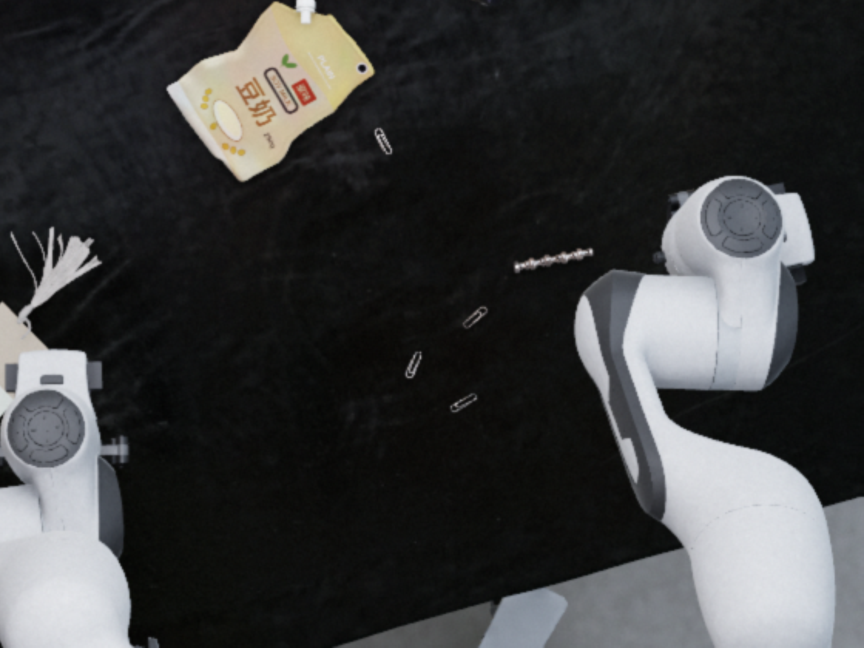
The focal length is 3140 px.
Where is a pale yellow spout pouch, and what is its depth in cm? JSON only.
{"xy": [272, 76], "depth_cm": 319.5}
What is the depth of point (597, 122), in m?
3.213
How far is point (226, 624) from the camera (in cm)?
310.4
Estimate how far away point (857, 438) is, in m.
3.151
